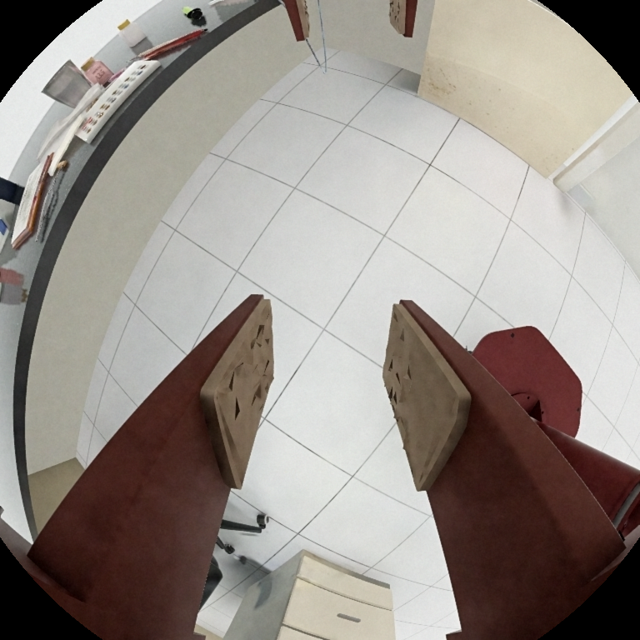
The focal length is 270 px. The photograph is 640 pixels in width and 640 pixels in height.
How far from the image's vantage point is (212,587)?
41.5 centimetres

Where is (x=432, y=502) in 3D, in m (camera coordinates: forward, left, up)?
(0.035, -0.019, -0.031)

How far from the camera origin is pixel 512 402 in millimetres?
27

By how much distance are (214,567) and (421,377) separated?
88.9 cm

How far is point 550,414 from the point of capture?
0.565 metres

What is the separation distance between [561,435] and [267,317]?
682mm

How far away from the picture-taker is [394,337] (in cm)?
6.2

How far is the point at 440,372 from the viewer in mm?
36

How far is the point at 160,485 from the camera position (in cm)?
1.9

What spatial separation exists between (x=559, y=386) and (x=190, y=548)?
944 mm

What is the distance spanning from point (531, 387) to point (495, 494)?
0.833 metres

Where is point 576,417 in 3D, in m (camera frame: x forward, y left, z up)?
(0.545, -0.846, -0.320)

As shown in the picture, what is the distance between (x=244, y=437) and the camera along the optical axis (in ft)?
0.134

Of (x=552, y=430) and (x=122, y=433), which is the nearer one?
(x=122, y=433)

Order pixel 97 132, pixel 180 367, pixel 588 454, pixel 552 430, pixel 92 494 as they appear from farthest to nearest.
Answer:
pixel 552 430, pixel 588 454, pixel 97 132, pixel 180 367, pixel 92 494

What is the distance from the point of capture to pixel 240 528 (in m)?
0.815

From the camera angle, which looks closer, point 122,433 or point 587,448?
point 122,433

